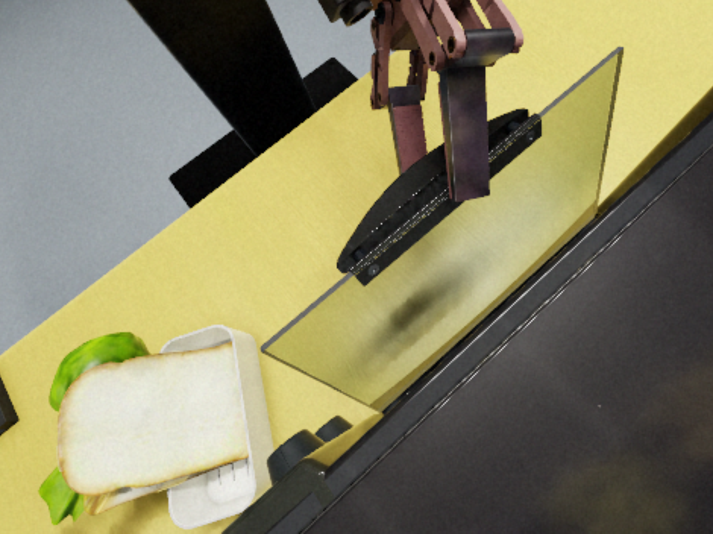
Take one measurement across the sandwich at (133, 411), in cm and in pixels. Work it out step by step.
Real span ≈ 13.0 cm
Opposite edges: (122, 332), (146, 494)
Span in pixels = √((146 − 122)² + (494 − 332)²) = 164 px
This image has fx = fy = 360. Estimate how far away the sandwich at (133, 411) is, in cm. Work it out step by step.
Depth = focal length × real span ÷ span in pixels = 360 × 13.0 ÷ 164 = 28.5 cm
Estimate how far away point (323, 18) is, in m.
1.529
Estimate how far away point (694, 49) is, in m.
0.437
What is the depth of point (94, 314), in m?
0.406
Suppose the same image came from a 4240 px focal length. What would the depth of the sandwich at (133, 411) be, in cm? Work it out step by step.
Depth = focal length × real span ÷ span in pixels = 4240 × 13.0 ÷ 164 = 336.1 cm
